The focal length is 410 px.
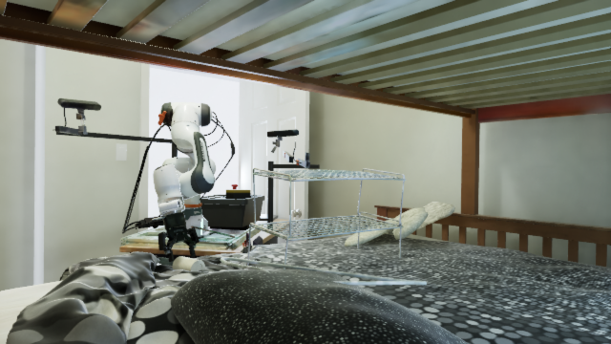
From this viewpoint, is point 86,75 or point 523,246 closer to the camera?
point 523,246

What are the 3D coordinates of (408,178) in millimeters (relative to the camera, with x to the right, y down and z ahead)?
(637, 39, 2559)

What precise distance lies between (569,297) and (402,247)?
770 millimetres

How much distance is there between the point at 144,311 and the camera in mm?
950

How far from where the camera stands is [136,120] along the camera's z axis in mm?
2912

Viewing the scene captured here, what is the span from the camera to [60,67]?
8.557ft

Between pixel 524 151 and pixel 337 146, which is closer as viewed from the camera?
pixel 524 151

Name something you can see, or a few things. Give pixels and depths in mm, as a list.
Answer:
- white wire shelf rack (313, 174): 1422 mm
- white clothes hanger (381, 281): 857 mm

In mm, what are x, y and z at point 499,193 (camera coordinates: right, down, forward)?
(1000, 111, 2122)

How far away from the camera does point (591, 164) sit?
5.949 ft

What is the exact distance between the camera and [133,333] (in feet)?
2.87

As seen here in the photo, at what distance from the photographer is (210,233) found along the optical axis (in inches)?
82.52

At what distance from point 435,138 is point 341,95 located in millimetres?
1123

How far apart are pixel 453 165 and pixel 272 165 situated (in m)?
1.04

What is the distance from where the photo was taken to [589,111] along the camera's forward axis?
170.0 cm

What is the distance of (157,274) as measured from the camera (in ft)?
4.38

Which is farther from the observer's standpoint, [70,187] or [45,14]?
[70,187]

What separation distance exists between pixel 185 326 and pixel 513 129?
185.4 cm
